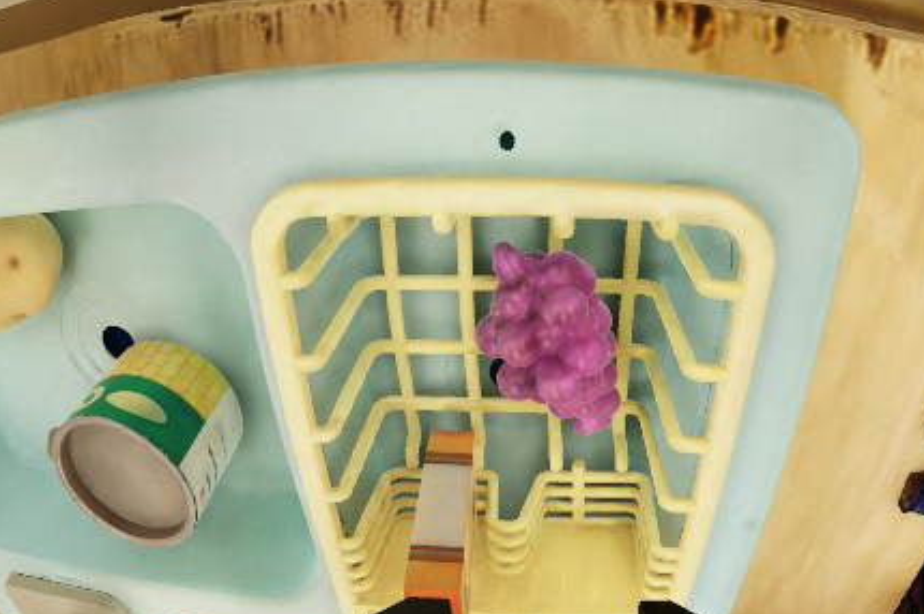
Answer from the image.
- What's the purple grapes at (557,368)'s width in centimeters? Return JSON.
- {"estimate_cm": 4}
- Need the farther of the can at (170,387) and the purple grapes at (557,368) from the camera. Return JSON.
- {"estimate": "can"}
